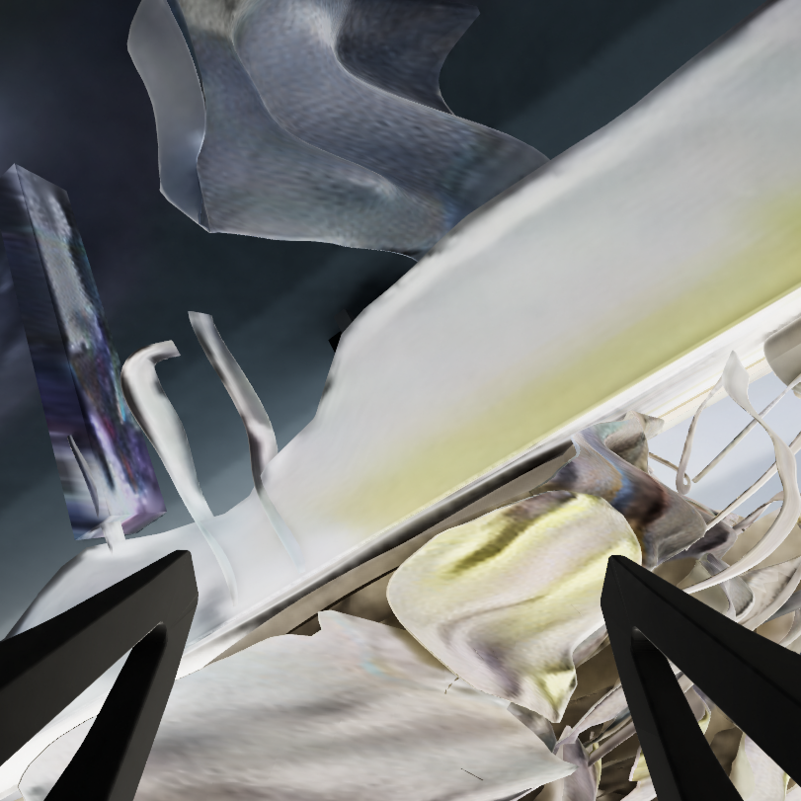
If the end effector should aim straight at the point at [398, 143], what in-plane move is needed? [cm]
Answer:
Roughly 0.5 cm left and 10.1 cm up.
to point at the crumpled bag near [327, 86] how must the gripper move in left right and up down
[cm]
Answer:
It needs 6.3 cm left and 14.5 cm up.
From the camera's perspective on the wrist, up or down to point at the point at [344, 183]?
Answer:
Up.
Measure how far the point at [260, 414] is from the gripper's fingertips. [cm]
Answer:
28.7 cm, roughly.
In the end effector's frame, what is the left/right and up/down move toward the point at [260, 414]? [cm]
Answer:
You'd move 10.6 cm left and 8.3 cm down.
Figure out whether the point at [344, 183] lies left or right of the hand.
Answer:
My answer: left.
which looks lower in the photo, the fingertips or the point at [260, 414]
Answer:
In the photo, the fingertips appear lower than the point at [260, 414].
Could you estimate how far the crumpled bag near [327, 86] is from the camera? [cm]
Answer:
Estimated at 41.7 cm.
